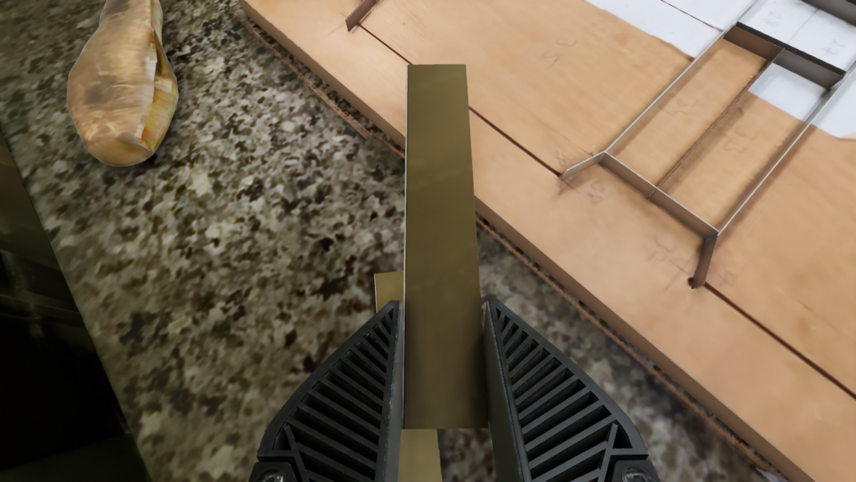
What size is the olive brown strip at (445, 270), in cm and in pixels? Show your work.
Physical size ~ 12.9 cm
Endpoints: (445, 64), (445, 429)
Size in the image = 429 - 64 = 365 px
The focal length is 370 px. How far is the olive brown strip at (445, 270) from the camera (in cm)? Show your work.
Distance = focal length * physical size / size in the image = 370 * 12.9 / 365 = 13.1 cm
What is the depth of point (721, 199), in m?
0.19
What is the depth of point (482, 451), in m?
0.17
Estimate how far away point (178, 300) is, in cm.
19.6
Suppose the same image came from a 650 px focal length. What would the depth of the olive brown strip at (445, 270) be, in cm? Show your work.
Distance = focal length * physical size / size in the image = 650 * 12.9 / 365 = 23.0 cm
